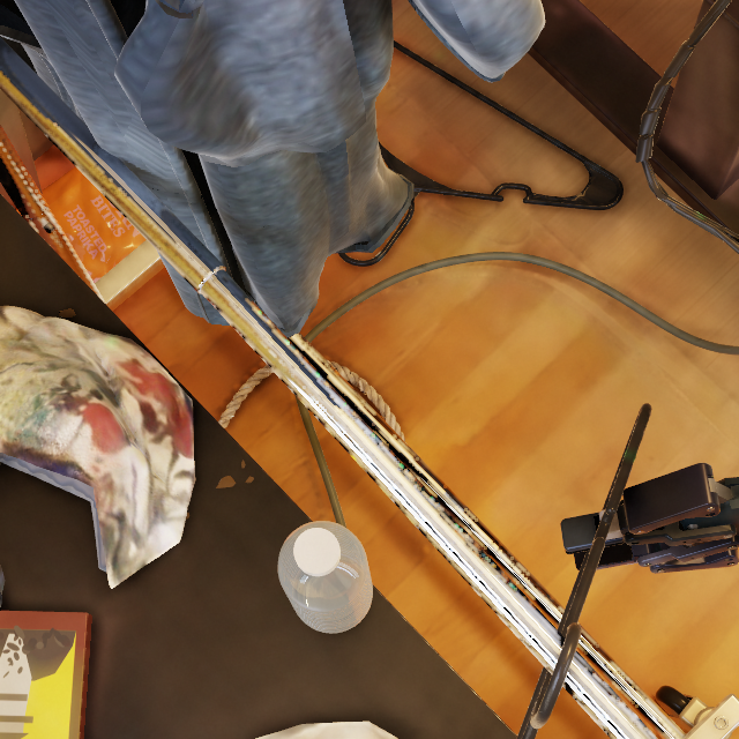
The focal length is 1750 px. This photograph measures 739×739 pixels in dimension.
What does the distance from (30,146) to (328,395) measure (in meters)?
1.029

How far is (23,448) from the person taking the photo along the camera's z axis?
1.279m

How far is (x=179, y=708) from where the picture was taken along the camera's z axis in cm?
129.3

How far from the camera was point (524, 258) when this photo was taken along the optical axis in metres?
1.846

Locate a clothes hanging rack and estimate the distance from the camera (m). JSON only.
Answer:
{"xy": [480, 572], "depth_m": 0.893}

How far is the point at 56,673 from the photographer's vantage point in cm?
128.2

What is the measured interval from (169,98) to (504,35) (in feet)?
0.505

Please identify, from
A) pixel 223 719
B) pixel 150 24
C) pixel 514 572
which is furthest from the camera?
pixel 514 572

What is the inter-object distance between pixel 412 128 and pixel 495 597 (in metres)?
1.076

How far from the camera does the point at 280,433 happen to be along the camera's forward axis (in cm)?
181.3

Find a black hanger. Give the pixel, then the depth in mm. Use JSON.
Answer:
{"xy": [569, 631], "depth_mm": 886}

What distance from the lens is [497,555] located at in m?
1.665

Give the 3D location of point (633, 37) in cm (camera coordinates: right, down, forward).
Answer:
(28.9, -36.4, 191.9)

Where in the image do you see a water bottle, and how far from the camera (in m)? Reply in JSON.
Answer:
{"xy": [333, 594], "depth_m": 1.148}

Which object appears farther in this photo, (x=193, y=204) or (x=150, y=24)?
(x=193, y=204)

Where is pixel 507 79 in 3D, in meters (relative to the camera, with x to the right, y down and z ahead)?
(0.150, -0.317, 1.911)

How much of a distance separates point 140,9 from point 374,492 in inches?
39.31

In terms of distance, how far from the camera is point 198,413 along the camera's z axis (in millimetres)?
1352

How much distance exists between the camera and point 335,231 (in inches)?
43.58

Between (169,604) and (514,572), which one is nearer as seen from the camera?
(169,604)
